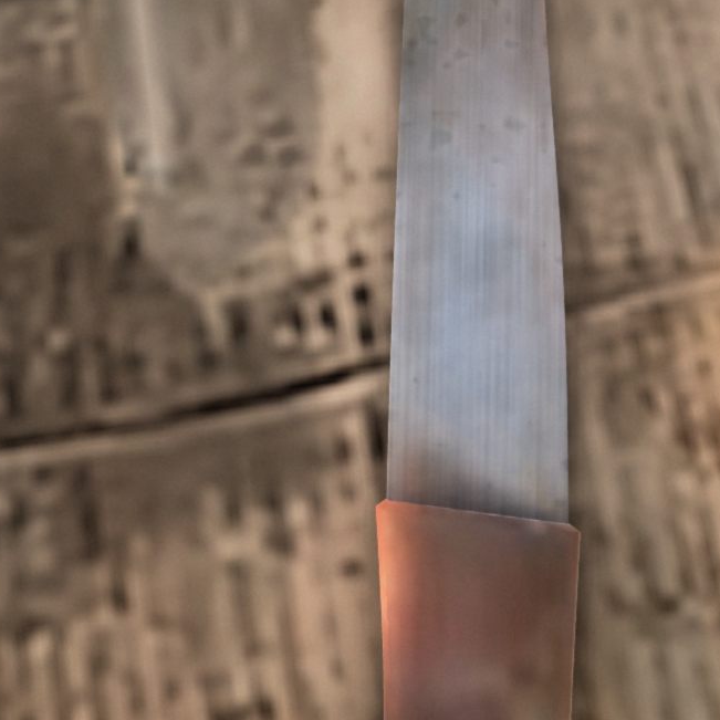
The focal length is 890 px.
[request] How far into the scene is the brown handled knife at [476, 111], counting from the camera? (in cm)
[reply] approx. 10.1 cm
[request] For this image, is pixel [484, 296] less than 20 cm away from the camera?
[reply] yes
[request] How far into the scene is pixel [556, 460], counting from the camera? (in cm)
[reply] approx. 9.7 cm
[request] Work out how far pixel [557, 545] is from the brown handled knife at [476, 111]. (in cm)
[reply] approx. 4.9 cm
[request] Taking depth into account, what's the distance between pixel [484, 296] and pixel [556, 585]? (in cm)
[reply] approx. 3.2 cm
